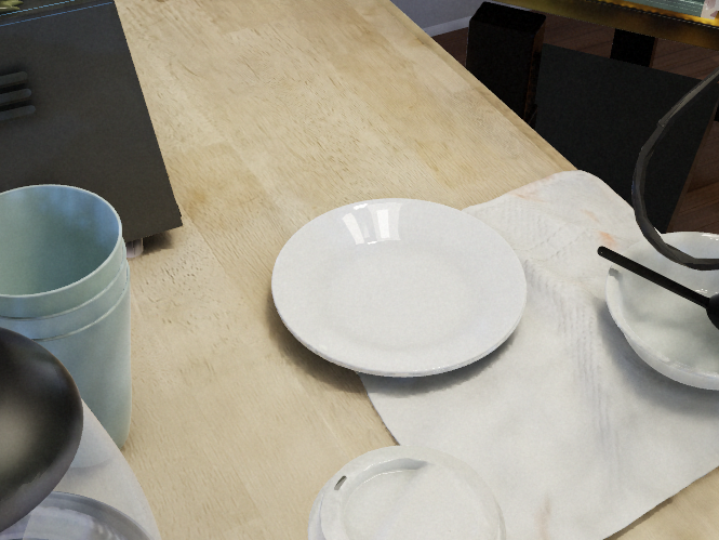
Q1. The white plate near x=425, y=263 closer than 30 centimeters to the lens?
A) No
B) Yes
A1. A) No

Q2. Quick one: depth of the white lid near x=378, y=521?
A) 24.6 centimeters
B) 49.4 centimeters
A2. B) 49.4 centimeters

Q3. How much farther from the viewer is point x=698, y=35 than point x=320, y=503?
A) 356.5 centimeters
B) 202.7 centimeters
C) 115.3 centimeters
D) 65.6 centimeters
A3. D) 65.6 centimeters

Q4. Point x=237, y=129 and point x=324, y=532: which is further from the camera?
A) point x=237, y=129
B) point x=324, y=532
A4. A) point x=237, y=129

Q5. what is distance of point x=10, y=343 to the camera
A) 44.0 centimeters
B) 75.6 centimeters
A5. A) 44.0 centimeters

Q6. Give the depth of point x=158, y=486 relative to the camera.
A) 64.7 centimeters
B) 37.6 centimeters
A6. A) 64.7 centimeters

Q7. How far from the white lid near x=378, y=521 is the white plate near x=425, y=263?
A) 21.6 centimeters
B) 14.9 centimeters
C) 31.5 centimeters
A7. C) 31.5 centimeters

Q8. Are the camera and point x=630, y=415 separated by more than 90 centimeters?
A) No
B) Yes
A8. A) No

